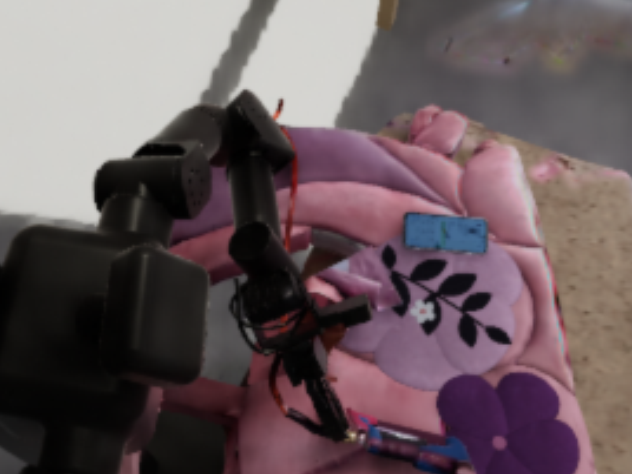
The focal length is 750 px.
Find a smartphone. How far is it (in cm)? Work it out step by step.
Position in the image: (468, 241)
Edge pixels: (403, 230), (488, 237)
Size in pixels = √((488 − 403)² + (237 − 230)²) = 85 px
Real size ≈ 16.3 cm
Distance from the camera = focal length × real size / size in pixels = 750 × 16.3 / 85 = 143.8 cm
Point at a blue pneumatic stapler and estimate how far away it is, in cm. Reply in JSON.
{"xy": [383, 444], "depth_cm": 119.9}
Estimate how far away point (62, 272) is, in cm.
92.9
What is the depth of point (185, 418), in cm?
221.7
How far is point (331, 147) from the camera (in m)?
1.545
